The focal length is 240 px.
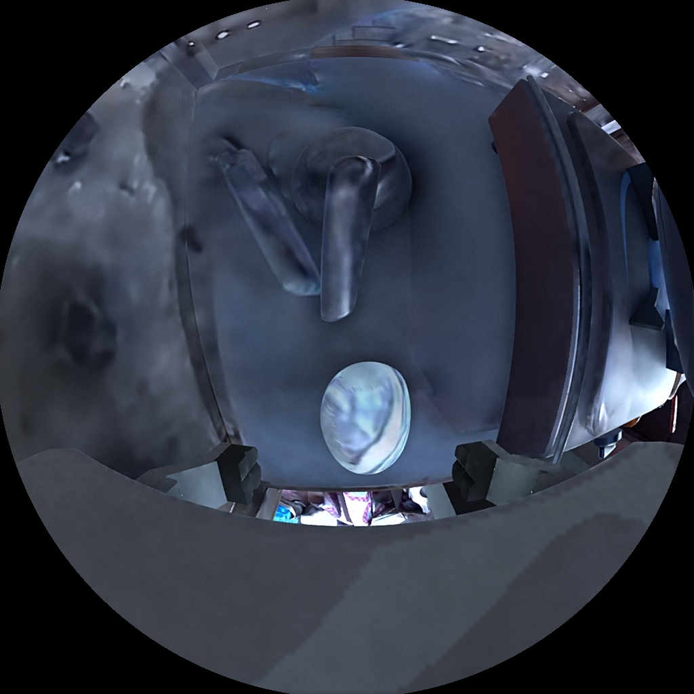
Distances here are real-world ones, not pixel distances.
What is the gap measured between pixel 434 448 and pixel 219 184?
0.360 m

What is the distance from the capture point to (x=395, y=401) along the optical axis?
0.634 ft

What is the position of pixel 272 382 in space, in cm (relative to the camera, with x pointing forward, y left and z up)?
(22.2, 7.1, -3.4)

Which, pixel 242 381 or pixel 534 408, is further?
pixel 242 381

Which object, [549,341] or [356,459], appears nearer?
[549,341]

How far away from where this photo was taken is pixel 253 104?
16.3 cm

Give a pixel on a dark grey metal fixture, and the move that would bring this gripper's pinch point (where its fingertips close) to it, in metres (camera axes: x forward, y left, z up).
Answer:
[371, 191], offset (0.018, -0.008, 0.123)

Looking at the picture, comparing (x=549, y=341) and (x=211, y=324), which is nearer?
(x=549, y=341)

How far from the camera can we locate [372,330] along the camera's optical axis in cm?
21.1

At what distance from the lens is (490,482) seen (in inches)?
2.57

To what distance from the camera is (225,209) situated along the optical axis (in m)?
0.190

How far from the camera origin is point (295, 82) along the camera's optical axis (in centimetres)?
15.6

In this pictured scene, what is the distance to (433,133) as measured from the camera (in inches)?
6.68

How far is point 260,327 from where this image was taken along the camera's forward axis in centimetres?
21.2

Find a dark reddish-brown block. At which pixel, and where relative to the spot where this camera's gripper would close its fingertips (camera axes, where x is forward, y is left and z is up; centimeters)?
(564, 307), offset (3.2, -14.5, 7.2)

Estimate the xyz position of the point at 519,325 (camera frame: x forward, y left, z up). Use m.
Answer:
(0.174, -0.151, 0.019)

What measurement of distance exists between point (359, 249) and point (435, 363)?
5.29 inches

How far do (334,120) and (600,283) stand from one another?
277mm

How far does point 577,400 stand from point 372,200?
17.8 cm
